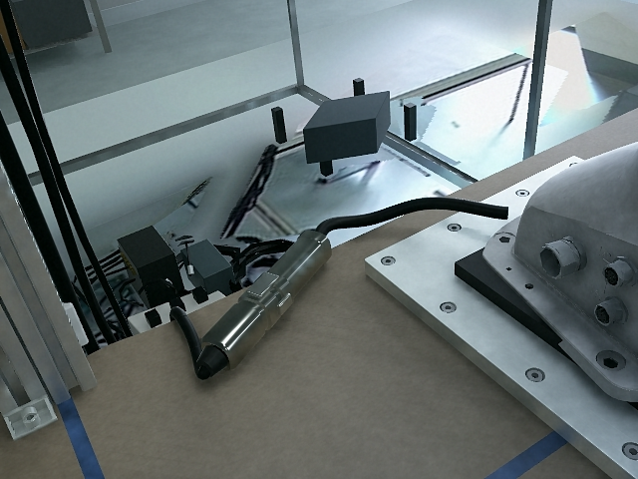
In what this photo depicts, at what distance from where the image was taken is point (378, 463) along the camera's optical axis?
380 mm

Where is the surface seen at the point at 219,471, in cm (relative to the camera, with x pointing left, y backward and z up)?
(5.9, -38.6, -13.9)

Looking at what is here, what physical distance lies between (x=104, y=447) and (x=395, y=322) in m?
0.215

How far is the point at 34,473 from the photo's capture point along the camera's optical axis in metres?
0.398

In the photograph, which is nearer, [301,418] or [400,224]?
[301,418]

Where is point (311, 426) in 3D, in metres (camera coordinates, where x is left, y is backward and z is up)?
(0.005, -0.406, -0.118)

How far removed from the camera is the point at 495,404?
0.406 metres

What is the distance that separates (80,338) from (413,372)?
23.7 centimetres

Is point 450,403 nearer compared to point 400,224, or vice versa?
point 450,403

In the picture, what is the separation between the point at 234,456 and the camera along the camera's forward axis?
15.50 inches

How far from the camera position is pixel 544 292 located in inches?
17.29

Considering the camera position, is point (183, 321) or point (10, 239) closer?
point (10, 239)

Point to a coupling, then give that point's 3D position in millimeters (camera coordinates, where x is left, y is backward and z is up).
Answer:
(221, 352), at (65, -435, -76)

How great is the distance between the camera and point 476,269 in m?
0.470

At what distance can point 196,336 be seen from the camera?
0.469 metres

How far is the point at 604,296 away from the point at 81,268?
0.344m

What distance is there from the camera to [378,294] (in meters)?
0.500

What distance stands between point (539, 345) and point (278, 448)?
7.15 inches
